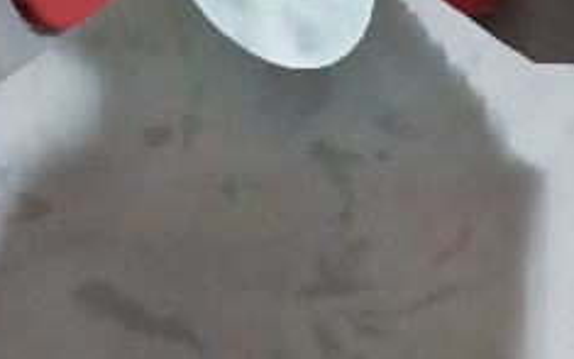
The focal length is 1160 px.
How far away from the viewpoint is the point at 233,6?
129 mm

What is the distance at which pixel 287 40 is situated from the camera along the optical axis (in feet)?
0.413

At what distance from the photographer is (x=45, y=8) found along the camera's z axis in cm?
10.9

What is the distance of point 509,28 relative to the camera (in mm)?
110

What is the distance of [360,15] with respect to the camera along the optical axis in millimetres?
128

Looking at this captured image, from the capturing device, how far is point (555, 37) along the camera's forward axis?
0.106 m

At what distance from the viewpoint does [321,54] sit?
127 mm
